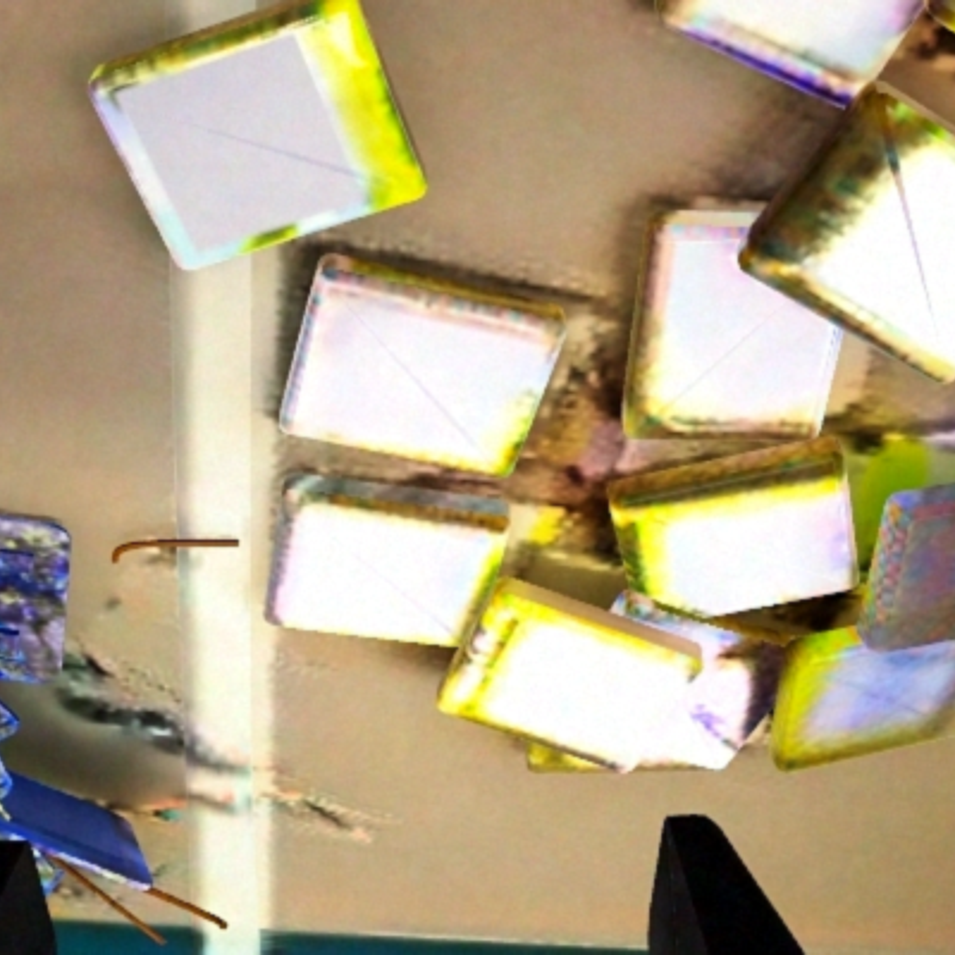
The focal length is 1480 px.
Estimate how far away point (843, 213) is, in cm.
17.0
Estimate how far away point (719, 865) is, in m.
0.094
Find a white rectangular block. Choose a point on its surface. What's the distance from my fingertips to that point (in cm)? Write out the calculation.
Where the fingertips would meet: pixel (348, 878), depth ~ 10.6 cm
White rectangular block: pixel (430, 404), depth ~ 19.3 cm
Ahead = object depth - fingertip depth = 19.3 - 10.6 = 8.7 cm
Right of the fingertips ~ 0.6 cm
Down from the fingertips ~ -3.8 cm
Distance = sqrt(ahead**2 + right**2 + down**2) = sqrt(8.7**2 + 0.6**2 + (-3.8)**2) = 9.5 cm
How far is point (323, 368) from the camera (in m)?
0.189
